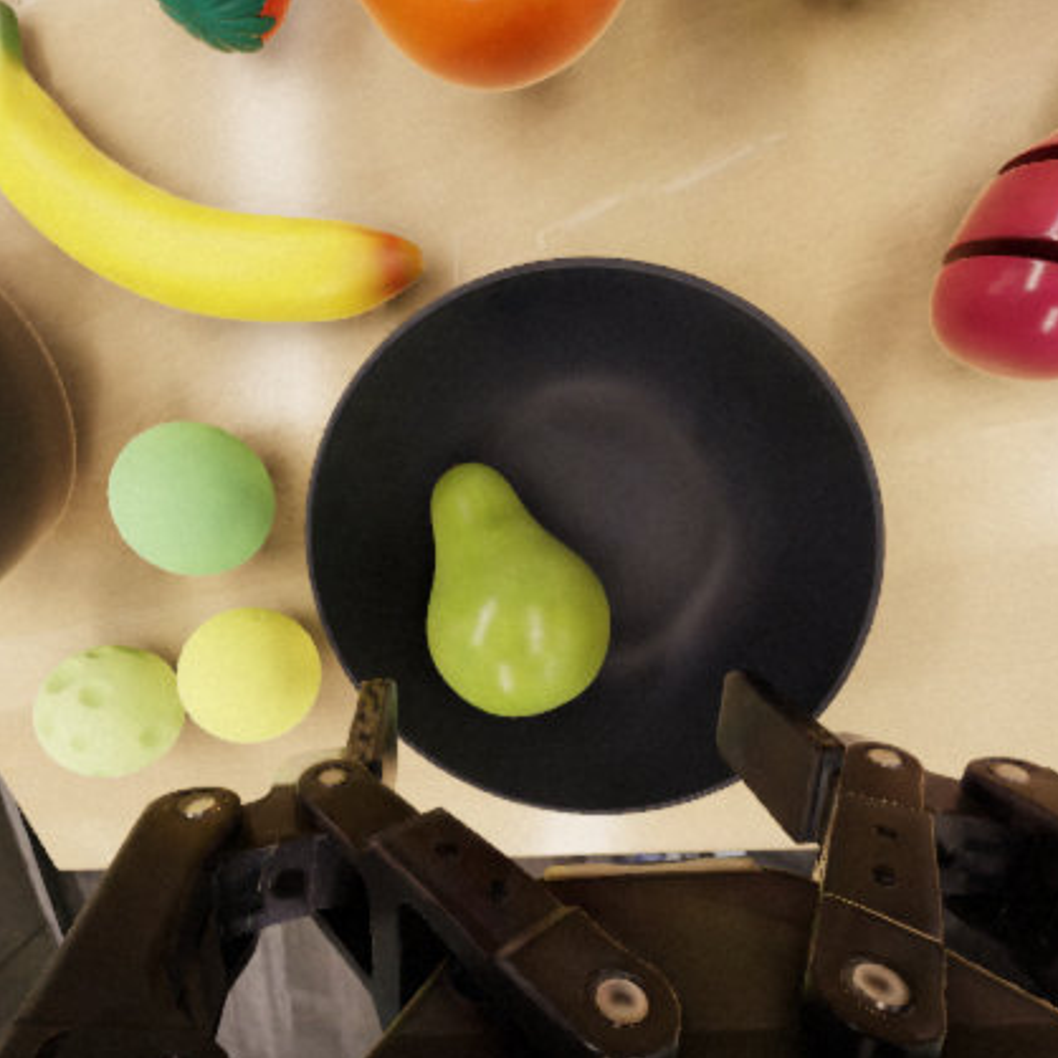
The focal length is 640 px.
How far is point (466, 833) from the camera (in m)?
0.083
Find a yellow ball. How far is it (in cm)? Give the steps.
Pixel: (254, 672)
Endpoints: (177, 674), (320, 674)
Size in pixels = 320 - 177 = 143 px
Real size ~ 5.7 cm
Depth = focal length * real size / size in pixels = 640 * 5.7 / 143 = 25.5 cm
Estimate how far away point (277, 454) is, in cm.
27.3
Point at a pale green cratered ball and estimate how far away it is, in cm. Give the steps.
Pixel: (72, 720)
Endpoints: (108, 645), (108, 776)
Size in pixels = 776 - 645 = 131 px
Real size ~ 6.2 cm
Depth = focal length * real size / size in pixels = 640 * 6.2 / 131 = 30.3 cm
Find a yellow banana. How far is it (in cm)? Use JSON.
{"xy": [213, 261], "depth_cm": 21.2}
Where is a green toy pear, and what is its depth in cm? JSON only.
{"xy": [555, 611], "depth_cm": 20.3}
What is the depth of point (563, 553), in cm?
21.7
